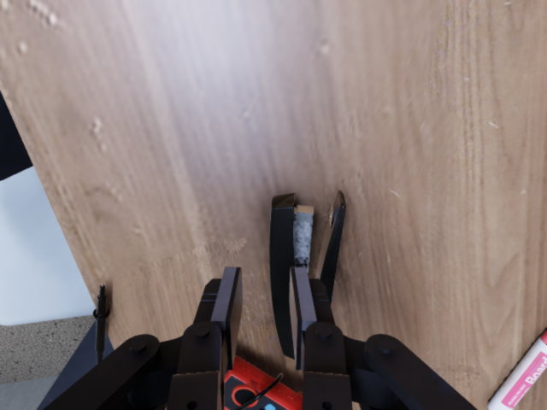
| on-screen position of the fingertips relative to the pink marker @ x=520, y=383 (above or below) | Above |
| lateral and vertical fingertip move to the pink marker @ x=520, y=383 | Right by 24.5 cm / down by 20.8 cm |
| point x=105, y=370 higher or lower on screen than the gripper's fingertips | Lower |
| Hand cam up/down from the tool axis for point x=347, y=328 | Down |
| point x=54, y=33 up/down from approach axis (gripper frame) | Up by 10.6 cm |
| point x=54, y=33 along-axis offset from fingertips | 15.7 cm |
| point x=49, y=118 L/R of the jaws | Left |
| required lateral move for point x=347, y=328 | Right |
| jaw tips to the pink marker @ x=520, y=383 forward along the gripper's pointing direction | 13.8 cm |
